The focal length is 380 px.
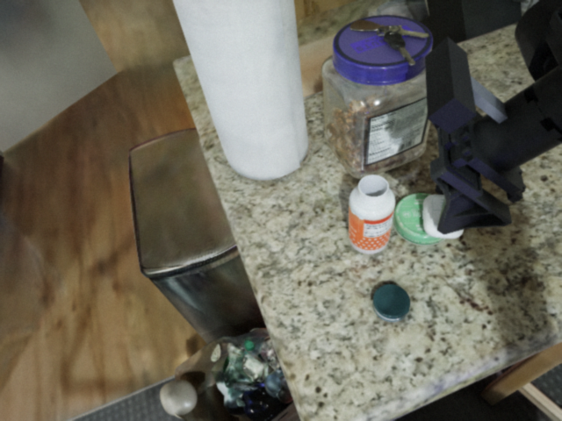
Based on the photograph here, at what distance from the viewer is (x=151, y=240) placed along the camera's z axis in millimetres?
921

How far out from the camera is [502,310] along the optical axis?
1.350 ft

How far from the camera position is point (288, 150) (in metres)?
0.539

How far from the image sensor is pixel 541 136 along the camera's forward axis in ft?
1.036

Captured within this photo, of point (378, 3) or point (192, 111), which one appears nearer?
point (192, 111)

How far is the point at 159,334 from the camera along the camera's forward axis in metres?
1.467

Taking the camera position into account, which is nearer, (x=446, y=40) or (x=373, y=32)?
(x=446, y=40)

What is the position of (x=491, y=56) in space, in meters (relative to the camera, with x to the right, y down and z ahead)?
(0.373, -0.273, 0.675)

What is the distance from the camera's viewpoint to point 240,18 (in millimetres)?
383

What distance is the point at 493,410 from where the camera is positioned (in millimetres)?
1176

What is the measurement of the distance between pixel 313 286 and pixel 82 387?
131.9 centimetres

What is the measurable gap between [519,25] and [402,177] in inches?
9.01

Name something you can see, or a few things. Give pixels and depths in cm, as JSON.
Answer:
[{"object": "white paper towel roll", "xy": [241, 90], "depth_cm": 44.8}]

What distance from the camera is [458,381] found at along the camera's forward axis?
0.380 metres

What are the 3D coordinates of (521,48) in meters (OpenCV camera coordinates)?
(0.224, -0.151, 0.355)

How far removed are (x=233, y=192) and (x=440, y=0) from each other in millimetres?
630

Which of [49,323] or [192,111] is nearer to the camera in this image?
[192,111]

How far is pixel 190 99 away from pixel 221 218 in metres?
0.294
